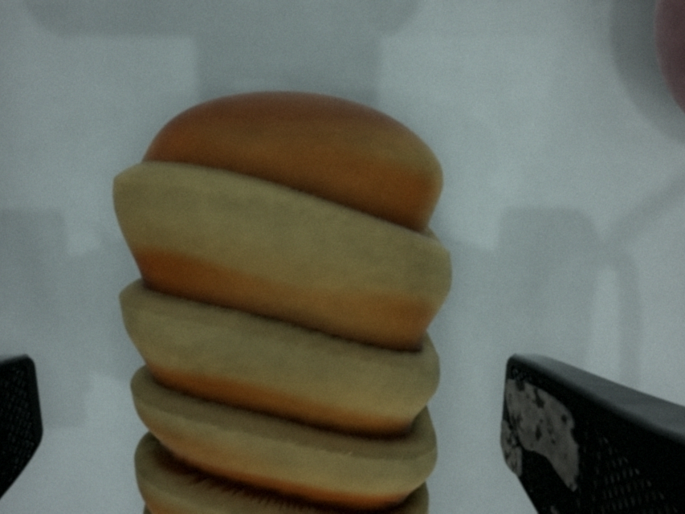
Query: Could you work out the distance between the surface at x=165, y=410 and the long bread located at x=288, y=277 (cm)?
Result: around 3.3 centimetres
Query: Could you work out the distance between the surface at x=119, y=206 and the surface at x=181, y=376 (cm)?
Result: around 3.1 centimetres
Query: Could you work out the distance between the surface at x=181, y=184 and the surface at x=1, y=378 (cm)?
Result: around 5.6 centimetres
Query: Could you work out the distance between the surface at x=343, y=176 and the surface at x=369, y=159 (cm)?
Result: around 0.5 centimetres
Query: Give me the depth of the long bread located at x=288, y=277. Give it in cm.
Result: around 7.6 centimetres
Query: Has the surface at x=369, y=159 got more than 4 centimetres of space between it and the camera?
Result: yes
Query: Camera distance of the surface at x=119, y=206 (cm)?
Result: around 8.1 centimetres
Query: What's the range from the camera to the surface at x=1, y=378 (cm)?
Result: around 9.2 centimetres
